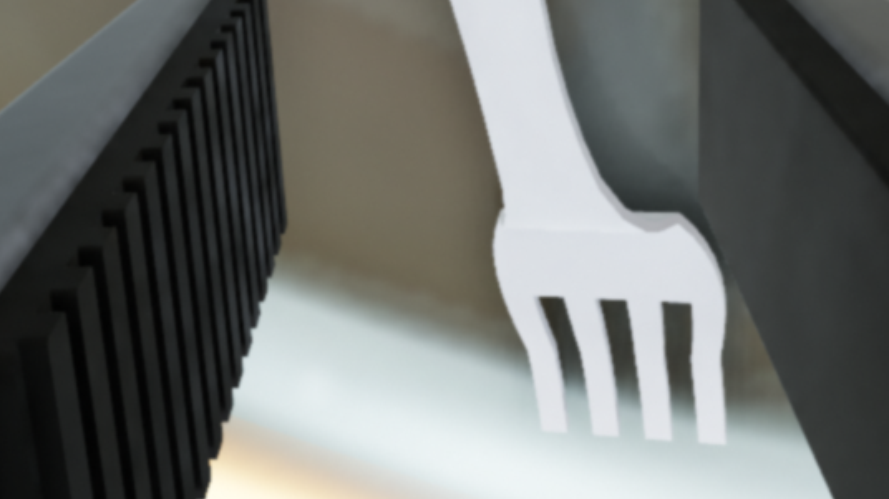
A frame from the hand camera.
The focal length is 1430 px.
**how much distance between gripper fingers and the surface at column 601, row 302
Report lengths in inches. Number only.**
2.6

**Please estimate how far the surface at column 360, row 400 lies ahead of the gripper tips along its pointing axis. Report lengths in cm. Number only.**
6.0

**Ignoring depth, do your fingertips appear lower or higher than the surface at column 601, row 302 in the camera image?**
higher

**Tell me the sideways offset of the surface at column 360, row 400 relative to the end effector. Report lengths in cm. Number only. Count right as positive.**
-1.5

